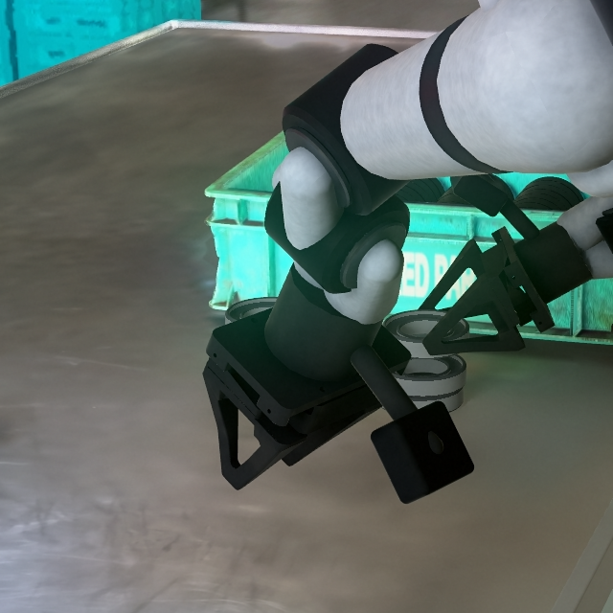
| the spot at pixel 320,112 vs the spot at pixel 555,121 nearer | spot at pixel 555,121 |
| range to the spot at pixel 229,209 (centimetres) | 170.6 |
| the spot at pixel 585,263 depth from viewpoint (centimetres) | 146.5 |
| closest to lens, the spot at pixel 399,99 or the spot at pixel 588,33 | spot at pixel 588,33 |
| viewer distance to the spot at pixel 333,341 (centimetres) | 93.0 |
